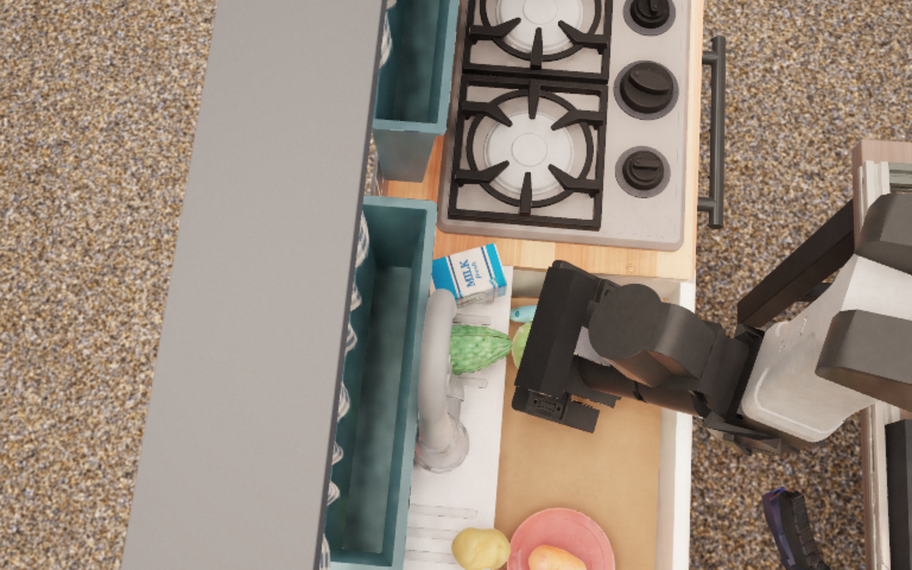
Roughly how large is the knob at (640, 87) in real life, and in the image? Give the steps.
Real span ≈ 4.7 cm
Opposite edges: (619, 87), (673, 87)
Span in the image = 673 - 619 = 54 px
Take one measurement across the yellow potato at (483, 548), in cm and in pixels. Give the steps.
Real span ≈ 4.6 cm
Opposite edges: (451, 548), (510, 548)
Span in the image = 510 - 451 = 59 px
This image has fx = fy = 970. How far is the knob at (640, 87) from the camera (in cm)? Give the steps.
Distance from the camera = focal length × real span / span in the image = 970 × 4.7 / 54 = 84.4 cm
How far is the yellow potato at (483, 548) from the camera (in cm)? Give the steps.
Distance from the camera = focal length × real span / span in the image = 970 × 4.6 / 59 = 75.6 cm
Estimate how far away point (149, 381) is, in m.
1.355
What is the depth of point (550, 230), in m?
0.838
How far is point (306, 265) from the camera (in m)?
0.298
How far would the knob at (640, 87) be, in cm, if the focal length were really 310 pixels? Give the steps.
Distance from the camera = focal length × real span / span in the image = 310 × 4.7 / 54 = 27.0 cm
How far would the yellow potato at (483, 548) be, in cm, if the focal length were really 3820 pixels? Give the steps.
Distance from the camera = focal length × real span / span in the image = 3820 × 4.6 / 59 = 297.8 cm
